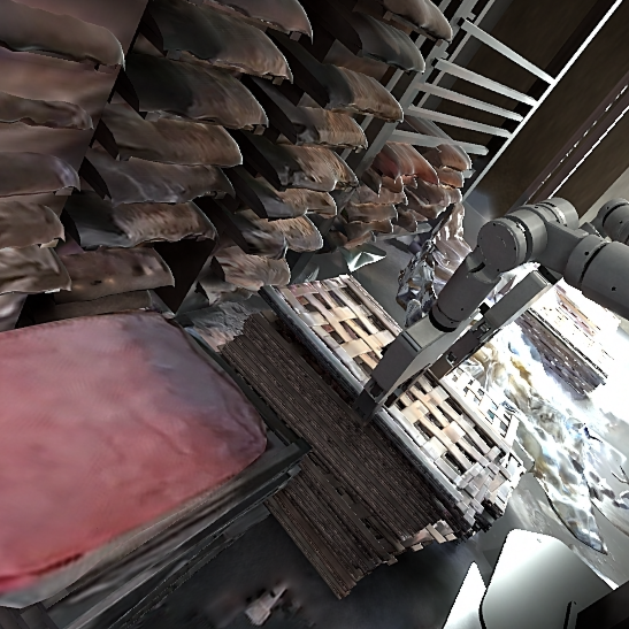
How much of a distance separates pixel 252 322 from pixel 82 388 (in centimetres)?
43.5

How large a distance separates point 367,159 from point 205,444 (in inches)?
44.54

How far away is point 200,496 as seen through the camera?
0.901m

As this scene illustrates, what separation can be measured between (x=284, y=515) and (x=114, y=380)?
0.559 meters

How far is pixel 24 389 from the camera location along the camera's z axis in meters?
0.877

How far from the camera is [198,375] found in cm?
110.0

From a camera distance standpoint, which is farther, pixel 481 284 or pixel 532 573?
pixel 532 573

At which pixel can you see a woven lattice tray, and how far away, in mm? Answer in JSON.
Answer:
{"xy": [405, 417], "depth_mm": 1182}

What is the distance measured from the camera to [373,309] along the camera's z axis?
1.450m

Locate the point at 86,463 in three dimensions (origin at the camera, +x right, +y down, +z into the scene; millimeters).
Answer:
(-302, 198, 844)

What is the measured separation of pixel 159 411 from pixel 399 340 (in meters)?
0.389

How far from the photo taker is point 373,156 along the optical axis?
1.878 m

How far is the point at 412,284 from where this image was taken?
2.540m

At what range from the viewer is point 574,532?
78.33 inches

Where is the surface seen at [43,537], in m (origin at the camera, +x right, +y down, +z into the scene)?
(-0.316, 0.259, 0.735)

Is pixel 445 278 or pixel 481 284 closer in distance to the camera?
pixel 481 284

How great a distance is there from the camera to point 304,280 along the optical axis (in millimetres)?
2173

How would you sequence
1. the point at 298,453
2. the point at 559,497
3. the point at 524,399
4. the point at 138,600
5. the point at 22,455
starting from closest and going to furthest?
1. the point at 22,455
2. the point at 138,600
3. the point at 298,453
4. the point at 559,497
5. the point at 524,399
